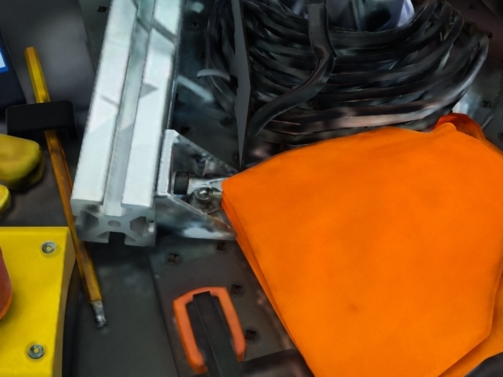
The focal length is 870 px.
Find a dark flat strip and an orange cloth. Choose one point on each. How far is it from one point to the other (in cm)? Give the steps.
Dark flat strip: pixel (243, 89), depth ≈ 43.8 cm
Orange cloth: pixel (314, 228), depth ≈ 42.8 cm
Offset in the image plane ≈ 7.8 cm
Depth offset = 43.8 − 42.8 = 1.0 cm
Total distance = √(offset in the image plane² + depth offset²) = √(7.8² + 1.0²) = 7.9 cm
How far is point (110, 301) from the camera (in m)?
0.436
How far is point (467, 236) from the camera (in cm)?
44.4
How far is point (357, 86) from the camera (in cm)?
51.1
